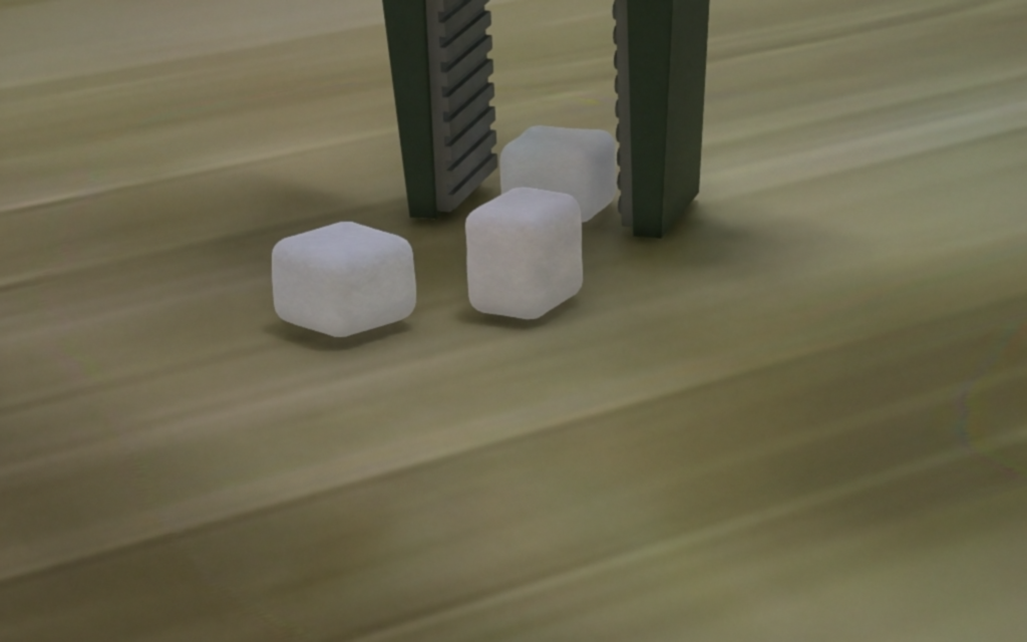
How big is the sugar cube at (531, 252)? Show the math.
Actual size: about 1.8 cm
Opposite edges: (467, 254), (581, 251)
Size in the image = sqrt((581 - 467)^2 + (254 - 251)^2) = 114 px
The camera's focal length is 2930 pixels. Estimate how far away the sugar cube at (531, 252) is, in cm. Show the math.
Distance = focal length * actual size / size in the image = 2930 * 1.8 / 114 = 46.3 cm
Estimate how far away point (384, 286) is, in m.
0.425
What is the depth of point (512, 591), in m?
0.340
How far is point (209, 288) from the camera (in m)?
0.451
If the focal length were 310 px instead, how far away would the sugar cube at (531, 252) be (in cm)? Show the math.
Distance = focal length * actual size / size in the image = 310 * 1.8 / 114 = 4.9 cm
